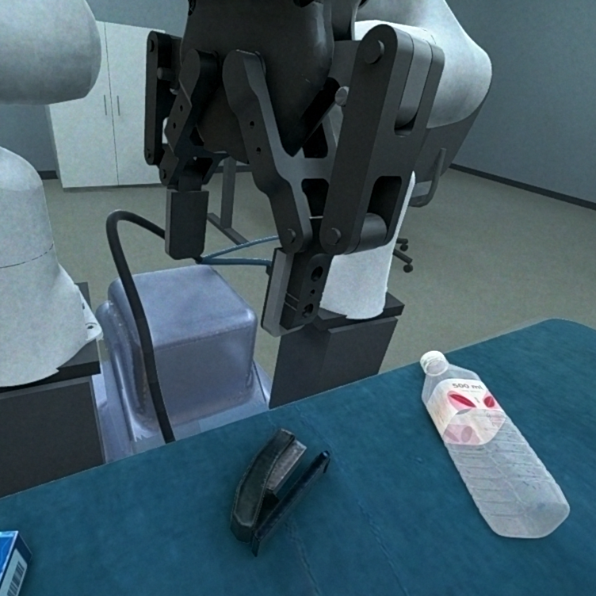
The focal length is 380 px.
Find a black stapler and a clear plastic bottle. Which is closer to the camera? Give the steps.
Black stapler: at (258, 511), depth ~ 32.2 cm
Clear plastic bottle: at (487, 444), depth ~ 36.6 cm
Comparison: 32.2 < 36.6
Closer to the camera: black stapler
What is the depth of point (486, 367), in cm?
56.1
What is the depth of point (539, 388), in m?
0.53
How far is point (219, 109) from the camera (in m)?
0.15
